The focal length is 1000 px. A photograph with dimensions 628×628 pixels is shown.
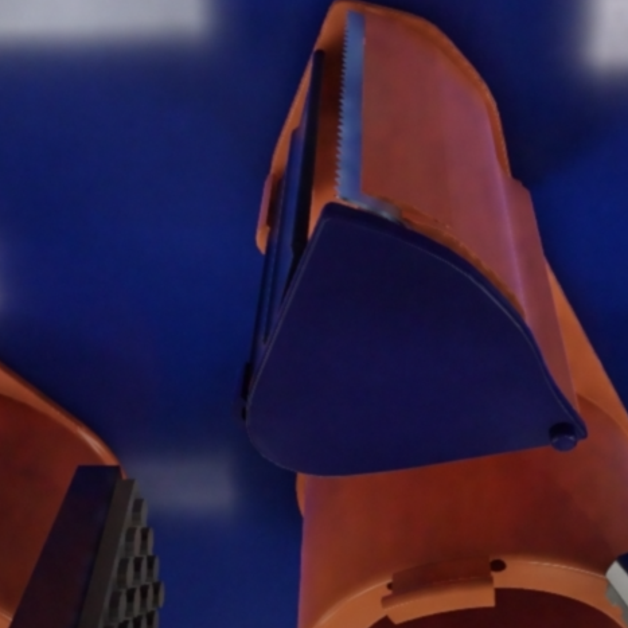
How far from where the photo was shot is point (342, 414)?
0.135m

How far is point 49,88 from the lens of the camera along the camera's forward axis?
0.174 meters

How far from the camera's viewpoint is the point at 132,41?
0.167 m

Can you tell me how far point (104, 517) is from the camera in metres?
0.112

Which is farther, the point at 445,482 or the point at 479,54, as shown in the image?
the point at 445,482

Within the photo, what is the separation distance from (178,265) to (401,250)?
0.290 ft

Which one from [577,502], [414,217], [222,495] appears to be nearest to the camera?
[414,217]

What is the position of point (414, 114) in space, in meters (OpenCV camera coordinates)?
(0.014, -0.028, 0.137)

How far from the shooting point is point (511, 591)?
0.829 feet

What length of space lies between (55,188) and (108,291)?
0.025 m

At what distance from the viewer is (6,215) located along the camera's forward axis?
19.2 cm

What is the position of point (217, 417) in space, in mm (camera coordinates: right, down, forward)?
(-21, 23, 224)

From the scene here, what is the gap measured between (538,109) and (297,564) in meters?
0.136

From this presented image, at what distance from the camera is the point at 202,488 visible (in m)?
0.239

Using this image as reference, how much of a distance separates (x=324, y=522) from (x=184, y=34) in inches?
3.89

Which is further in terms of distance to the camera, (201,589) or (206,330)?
(201,589)

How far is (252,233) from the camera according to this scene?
0.628 ft

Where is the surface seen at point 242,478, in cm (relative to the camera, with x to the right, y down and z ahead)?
(-1.6, 3.8, 23.6)

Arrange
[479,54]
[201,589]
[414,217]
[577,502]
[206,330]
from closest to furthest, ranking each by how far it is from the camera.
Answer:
[414,217] → [479,54] → [577,502] → [206,330] → [201,589]

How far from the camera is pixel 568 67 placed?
0.166 metres

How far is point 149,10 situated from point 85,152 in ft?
0.102

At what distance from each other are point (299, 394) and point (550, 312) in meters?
0.044
